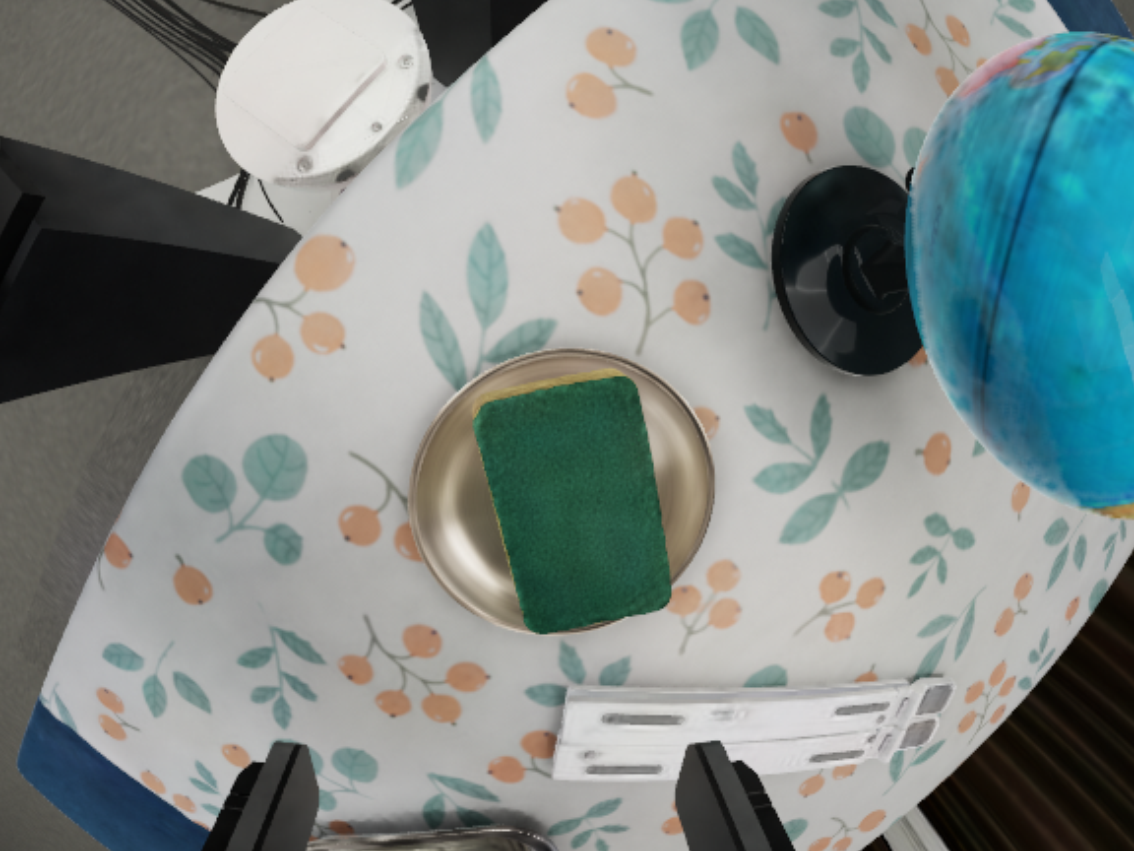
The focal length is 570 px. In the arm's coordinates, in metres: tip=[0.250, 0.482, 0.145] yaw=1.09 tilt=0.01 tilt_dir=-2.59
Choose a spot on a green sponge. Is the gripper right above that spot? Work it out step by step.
Green sponge: at (569, 576)
Where the gripper would land: (498, 529)
Gap right in the image ≈ 0.030 m
Gap up in the image ≈ -0.009 m
Image right, in the arm's axes = (cos(yaw), sin(yaw)) = (cos(1.09), sin(1.09)) = (0.462, 0.887)
Image up, in the arm's axes = (-sin(yaw), cos(yaw)) = (-0.887, 0.462)
Move = gap right × image right + gap up × image up = 0.030 × (0.462, 0.887) + (-0.009) × (-0.887, 0.462) = (0.022, 0.022) m
Goal = tip + move = (0.250, 0.482) + (0.022, 0.022) = (0.272, 0.504) m
Length of the move = √(0.022² + 0.022²) = 0.031 m
Lined up (within 0.02 m)? 0.031 ≥ 0.02, so no
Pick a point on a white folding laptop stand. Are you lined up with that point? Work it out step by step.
White folding laptop stand: at (786, 729)
Where the gripper would land: (498, 529)
Gap right in the image ≈ 0.170 m
Gap up in the image ≈ -0.125 m
Image right, in the arm's axes = (cos(yaw), sin(yaw)) = (cos(1.09), sin(1.09)) = (0.462, 0.887)
Image up, in the arm's axes = (-sin(yaw), cos(yaw)) = (-0.887, 0.462)
Move = gap right × image right + gap up × image up = 0.170 × (0.462, 0.887) + (-0.125) × (-0.887, 0.462) = (0.189, 0.093) m
Goal = tip + move = (0.250, 0.482) + (0.189, 0.093) = (0.439, 0.575) m
Length of the move = √(0.189² + 0.093²) = 0.211 m
Lined up (within 0.02 m)? 0.211 ≥ 0.02, so no
